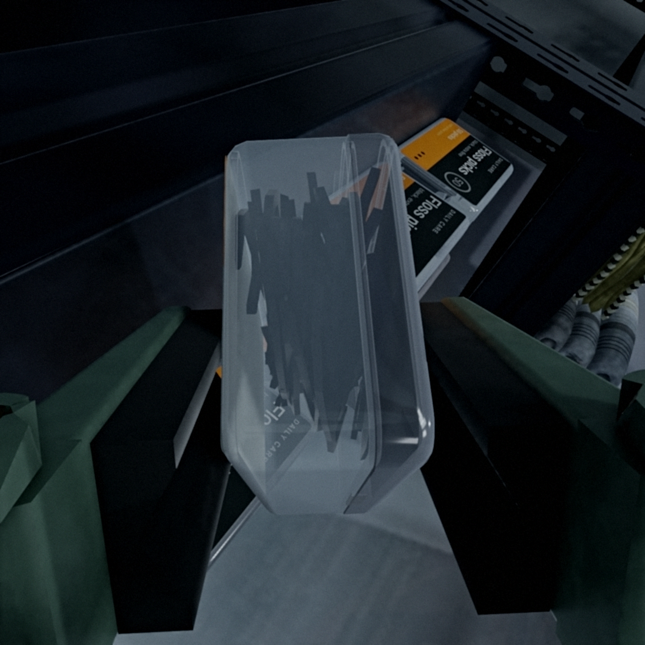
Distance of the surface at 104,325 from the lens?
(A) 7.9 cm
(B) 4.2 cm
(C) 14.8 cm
(C) 14.8 cm
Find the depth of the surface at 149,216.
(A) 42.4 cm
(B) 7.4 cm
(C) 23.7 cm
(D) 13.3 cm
(D) 13.3 cm
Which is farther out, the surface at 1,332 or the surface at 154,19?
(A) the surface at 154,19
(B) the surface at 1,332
(A) the surface at 154,19
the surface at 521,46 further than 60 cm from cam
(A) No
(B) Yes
(A) No
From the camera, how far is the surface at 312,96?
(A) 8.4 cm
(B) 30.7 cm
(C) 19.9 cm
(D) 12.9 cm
(C) 19.9 cm
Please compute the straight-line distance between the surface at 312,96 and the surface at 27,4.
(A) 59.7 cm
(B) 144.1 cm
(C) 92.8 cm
(A) 59.7 cm
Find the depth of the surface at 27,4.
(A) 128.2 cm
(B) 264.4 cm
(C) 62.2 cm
(C) 62.2 cm
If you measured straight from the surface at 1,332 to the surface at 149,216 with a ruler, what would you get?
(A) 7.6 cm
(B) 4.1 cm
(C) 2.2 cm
(B) 4.1 cm
